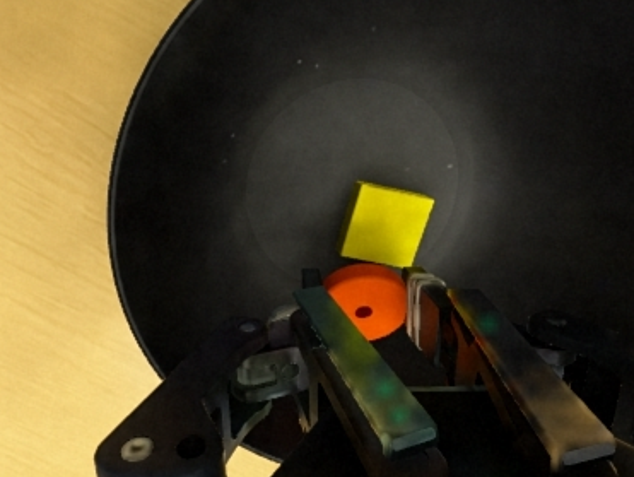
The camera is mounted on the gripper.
Looking through the camera, pixel [236, 221] is about 177 millimetres away.
Looking through the camera, the yellow block @ [395, 235] is about 184 millimetres away.
From the viewpoint of this photo, pixel [57, 313] is 177 millimetres away.
